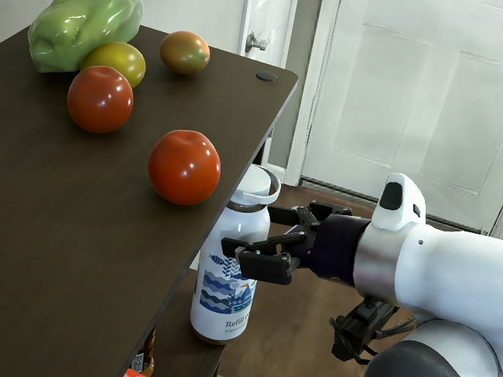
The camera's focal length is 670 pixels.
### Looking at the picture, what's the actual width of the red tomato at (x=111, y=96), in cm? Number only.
5.5

